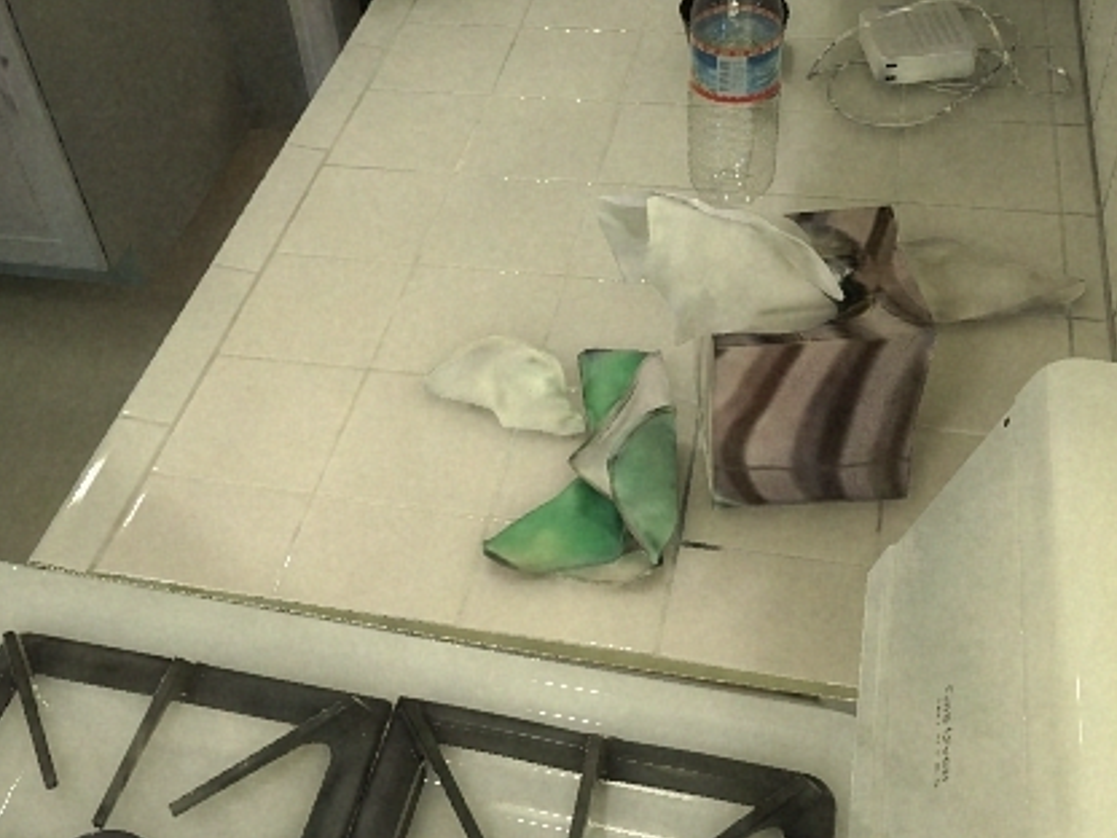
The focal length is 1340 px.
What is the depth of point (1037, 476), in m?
0.466
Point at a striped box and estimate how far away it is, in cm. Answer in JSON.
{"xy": [806, 388], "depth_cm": 70.8}
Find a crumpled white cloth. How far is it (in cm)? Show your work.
Position in the image: (484, 369)
Edges: (499, 420), (525, 341)
Size in the image = sqrt((525 - 499)**2 + (420 - 341)**2) = 83 px
Actual size ~ 5.5 cm
Depth = focal length * actual size / size in the image = 1340 * 5.5 / 83 = 88.8 cm
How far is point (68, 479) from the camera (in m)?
2.127
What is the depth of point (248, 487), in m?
0.828
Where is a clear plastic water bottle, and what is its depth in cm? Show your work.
Position in the image: (737, 22)
Edges: (690, 68), (781, 71)
Size in the image = sqrt((781 - 690)**2 + (71 - 68)**2) = 91 px
Actual size ~ 6.1 cm
Depth = focal length * actual size / size in the image = 1340 * 6.1 / 91 = 89.8 cm
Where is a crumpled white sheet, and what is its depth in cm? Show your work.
Position in the image: (782, 272)
Edges: (620, 272), (815, 250)
Size in the image = sqrt((815 - 620)**2 + (272 - 250)**2) = 196 px
Actual size ~ 10.5 cm
Depth = focal length * actual size / size in the image = 1340 * 10.5 / 196 = 71.8 cm
